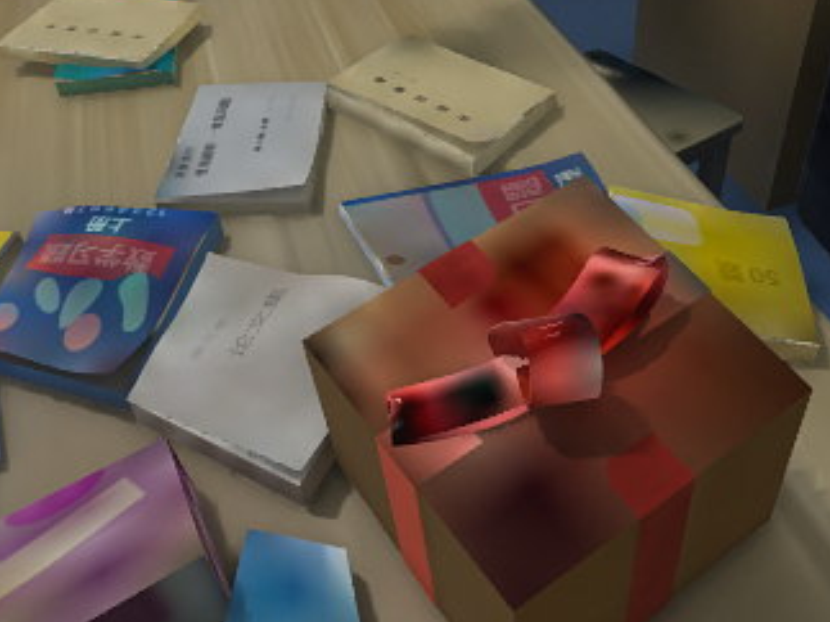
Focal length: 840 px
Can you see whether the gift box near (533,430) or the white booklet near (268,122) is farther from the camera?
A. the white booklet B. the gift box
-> A
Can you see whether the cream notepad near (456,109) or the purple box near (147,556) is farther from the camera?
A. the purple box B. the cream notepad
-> B
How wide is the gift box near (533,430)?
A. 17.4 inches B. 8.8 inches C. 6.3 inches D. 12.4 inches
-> B
